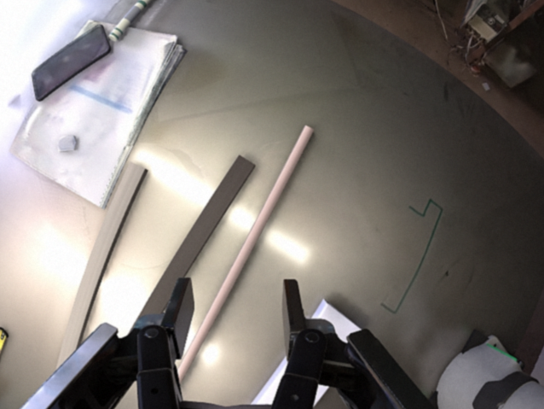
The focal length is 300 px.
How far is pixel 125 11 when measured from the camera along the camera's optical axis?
0.416 m

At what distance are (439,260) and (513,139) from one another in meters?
0.296

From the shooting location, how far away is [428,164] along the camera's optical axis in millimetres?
422

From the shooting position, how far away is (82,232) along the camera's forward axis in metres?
0.383

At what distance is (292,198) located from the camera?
1.329ft

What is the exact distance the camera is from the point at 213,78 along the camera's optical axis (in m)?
0.413

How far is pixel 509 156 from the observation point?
1.428 ft

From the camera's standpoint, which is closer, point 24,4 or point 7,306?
point 7,306

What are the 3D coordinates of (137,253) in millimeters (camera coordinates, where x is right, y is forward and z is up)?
(-187, 387, -68)

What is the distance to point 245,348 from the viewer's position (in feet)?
1.262

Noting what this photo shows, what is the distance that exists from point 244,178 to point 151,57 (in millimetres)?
246

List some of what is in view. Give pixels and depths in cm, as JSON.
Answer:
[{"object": "dark phone", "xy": [94, 38], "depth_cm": 39.4}, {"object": "grey electrical box", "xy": [490, 7], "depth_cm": 93.8}, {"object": "light grey bar", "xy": [120, 198], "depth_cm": 37.8}]

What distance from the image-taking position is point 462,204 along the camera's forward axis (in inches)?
16.55

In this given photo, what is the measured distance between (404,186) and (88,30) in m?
0.598

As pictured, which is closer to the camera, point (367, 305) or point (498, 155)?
point (367, 305)

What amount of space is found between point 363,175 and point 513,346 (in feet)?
1.537

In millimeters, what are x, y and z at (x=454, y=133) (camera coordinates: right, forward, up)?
(305, 429, 118)
